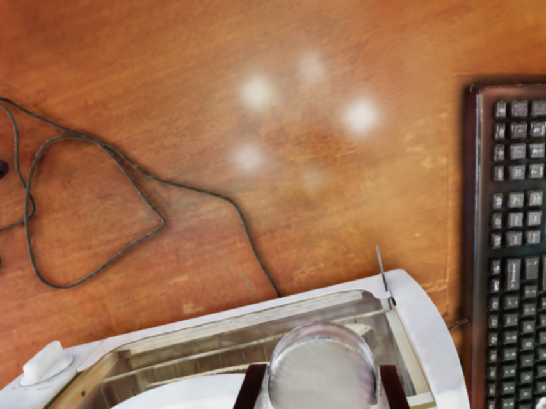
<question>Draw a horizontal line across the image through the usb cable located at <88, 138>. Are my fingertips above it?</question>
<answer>No.</answer>
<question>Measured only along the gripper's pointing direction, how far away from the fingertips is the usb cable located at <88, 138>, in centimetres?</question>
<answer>~22.7 centimetres.</answer>
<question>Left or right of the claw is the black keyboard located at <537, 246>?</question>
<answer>Right.</answer>
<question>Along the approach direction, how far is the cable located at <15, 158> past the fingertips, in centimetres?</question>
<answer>~20.4 centimetres.</answer>
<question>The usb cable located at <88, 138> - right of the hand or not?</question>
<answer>No.</answer>
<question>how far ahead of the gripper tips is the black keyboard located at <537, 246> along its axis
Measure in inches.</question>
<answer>~8.9 inches.</answer>
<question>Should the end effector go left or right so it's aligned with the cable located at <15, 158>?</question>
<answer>Left.</answer>
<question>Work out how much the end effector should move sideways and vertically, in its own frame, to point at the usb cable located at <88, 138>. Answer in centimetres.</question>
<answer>Left: 22.1 centimetres; up: 9.8 centimetres.</answer>
